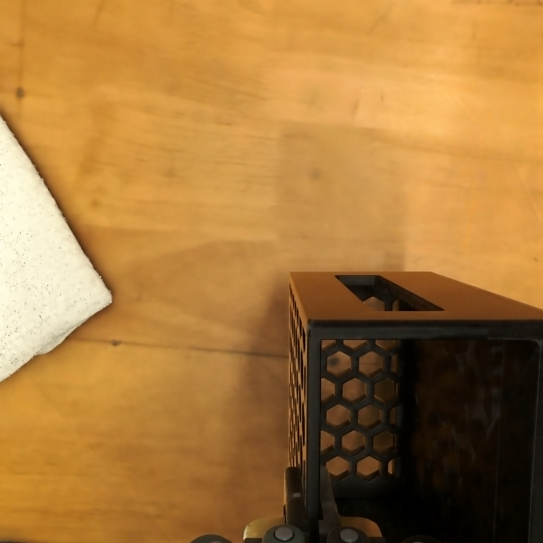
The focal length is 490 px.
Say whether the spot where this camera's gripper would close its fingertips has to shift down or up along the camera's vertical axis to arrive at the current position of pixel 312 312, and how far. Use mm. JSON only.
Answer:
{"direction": "up", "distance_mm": 68}

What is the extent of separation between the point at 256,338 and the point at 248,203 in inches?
3.44

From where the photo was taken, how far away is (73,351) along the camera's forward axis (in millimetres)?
322

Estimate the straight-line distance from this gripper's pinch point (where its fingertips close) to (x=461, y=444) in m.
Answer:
0.069

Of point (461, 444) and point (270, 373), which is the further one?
point (270, 373)

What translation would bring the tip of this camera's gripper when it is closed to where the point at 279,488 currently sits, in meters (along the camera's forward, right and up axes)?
(0.153, -0.007, -0.066)

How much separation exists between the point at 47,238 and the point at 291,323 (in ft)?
0.533

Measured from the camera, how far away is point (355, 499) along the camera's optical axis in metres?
0.279

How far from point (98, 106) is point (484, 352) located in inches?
10.29

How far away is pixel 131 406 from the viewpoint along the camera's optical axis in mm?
326

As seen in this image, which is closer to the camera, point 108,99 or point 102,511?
point 108,99

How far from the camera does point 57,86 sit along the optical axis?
0.305 meters

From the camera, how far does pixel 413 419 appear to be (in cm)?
26.7

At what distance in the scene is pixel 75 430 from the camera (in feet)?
1.075

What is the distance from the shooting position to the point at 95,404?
0.326 m

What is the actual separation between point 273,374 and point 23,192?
0.192m

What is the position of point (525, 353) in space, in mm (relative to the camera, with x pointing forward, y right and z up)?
(149, 77, -25)

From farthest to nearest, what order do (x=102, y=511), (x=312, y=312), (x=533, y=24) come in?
(x=102, y=511) → (x=533, y=24) → (x=312, y=312)

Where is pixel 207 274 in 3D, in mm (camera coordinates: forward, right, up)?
(318, -42, -2)

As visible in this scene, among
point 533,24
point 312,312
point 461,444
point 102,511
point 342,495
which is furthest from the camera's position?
point 102,511

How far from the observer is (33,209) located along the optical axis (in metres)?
0.298

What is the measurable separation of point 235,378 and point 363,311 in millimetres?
186

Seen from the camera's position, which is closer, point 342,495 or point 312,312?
point 312,312

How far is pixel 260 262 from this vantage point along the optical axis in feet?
1.040

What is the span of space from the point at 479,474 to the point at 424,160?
0.641 ft

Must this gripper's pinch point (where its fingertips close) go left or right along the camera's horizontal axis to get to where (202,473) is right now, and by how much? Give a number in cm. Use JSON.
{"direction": "left", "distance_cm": 5.9}

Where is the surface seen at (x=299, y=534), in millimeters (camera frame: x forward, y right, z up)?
(134, 8, -72)
